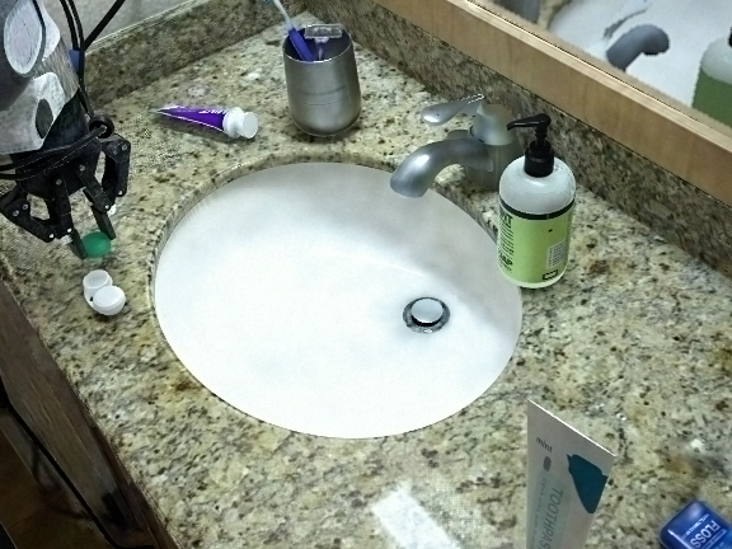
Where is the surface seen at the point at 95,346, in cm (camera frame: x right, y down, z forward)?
(-26.3, 7.0, 86.2)

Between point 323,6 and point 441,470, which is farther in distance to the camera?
point 323,6

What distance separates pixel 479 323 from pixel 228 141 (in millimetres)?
370

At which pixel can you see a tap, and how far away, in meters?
(488, 169), 0.948 meters

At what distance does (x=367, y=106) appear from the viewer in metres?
1.10

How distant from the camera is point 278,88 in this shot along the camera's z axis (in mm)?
1139

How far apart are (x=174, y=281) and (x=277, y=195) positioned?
0.18m

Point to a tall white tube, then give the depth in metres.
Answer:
(558,522), 0.588 metres

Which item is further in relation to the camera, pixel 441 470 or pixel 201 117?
pixel 201 117

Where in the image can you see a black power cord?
(1, 392)

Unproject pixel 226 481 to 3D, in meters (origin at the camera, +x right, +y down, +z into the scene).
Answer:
(-0.117, 0.174, 0.747)

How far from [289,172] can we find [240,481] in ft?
1.47

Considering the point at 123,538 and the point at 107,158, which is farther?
the point at 123,538

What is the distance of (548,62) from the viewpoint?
2.971 feet

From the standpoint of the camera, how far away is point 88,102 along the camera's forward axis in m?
0.78

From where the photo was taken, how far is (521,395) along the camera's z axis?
2.567 feet

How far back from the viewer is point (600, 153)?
2.991 ft

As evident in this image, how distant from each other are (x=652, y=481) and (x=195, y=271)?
1.822 feet

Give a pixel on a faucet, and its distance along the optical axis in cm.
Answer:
(486, 127), 91.8 cm

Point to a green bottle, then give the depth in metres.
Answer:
[525, 215], 0.792 metres

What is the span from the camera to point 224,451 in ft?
2.52

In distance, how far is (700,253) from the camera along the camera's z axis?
86.8cm
